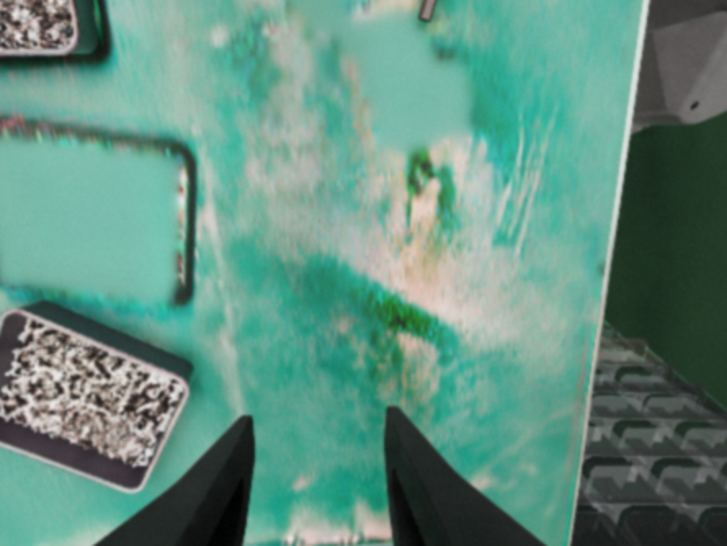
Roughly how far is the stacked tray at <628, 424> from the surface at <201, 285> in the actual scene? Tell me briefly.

About 621 millimetres, straight-line.

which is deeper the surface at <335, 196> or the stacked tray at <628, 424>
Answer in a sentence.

The stacked tray at <628, 424> sits farther back.

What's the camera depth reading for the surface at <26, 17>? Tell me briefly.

142 millimetres or so.

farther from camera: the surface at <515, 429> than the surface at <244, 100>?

yes

